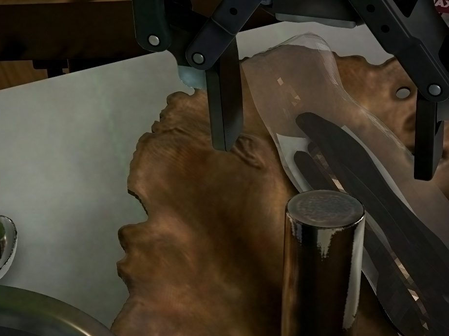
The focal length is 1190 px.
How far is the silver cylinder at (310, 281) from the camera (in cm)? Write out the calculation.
Physical size ≈ 3.3 cm
Edge pixels: (282, 280), (360, 283)
Apparent size = √((360 - 282)² + (283 - 280)²) = 78 px
Depth = focal length × physical size / apparent size = 1190 × 3.3 / 78 = 50.3 cm
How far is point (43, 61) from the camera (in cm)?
209.8
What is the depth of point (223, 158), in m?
0.614
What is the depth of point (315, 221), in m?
0.487
